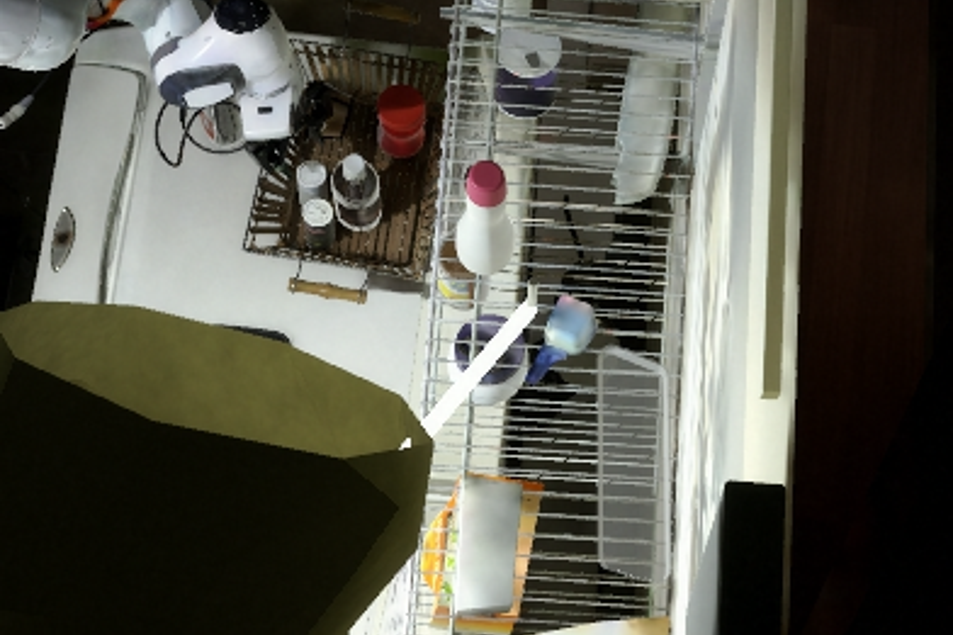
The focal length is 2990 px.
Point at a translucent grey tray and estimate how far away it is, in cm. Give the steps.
Pixel: (628, 426)
Edge pixels: (632, 353), (635, 578)
Apparent size = √((635 - 632)² + (578 - 353)²) = 225 px
Physical size ≈ 26.7 cm
Depth = focal length · physical size / apparent size = 2990 · 26.7 / 225 = 354.8 cm
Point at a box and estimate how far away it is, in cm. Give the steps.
Pixel: (489, 514)
Edge pixels: (482, 615), (493, 479)
Apparent size = √((493 - 482)² + (615 - 479)²) = 136 px
Physical size ≈ 15.6 cm
Depth = focal length · physical size / apparent size = 2990 · 15.6 / 136 = 343.0 cm
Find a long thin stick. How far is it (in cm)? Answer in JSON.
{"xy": [601, 633], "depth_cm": 336.3}
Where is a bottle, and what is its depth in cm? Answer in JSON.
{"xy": [353, 208], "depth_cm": 413.5}
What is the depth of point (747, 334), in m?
2.937
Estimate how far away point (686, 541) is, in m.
3.644
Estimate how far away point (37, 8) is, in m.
3.663
